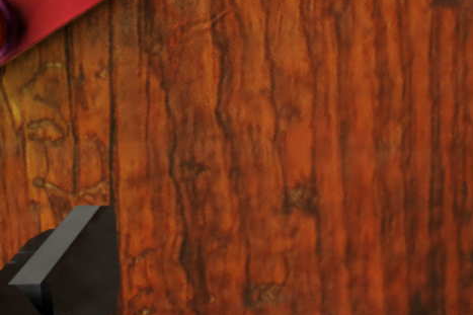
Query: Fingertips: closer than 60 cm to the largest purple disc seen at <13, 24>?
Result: Yes
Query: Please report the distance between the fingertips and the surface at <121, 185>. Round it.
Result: The surface at <121, 185> is 36 cm away.
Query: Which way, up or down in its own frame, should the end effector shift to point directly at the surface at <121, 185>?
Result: In the gripper's own frame, pointing straight at the surface at <121, 185> requires the gripper to move down.
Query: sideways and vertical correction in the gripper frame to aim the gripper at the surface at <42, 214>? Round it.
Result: In the gripper's own frame, pointing the fingers straight at the surface at <42, 214> calls for a shift of 19 cm to the left and 12 cm down.
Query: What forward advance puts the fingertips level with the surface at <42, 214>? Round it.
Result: That'd be 32 cm.
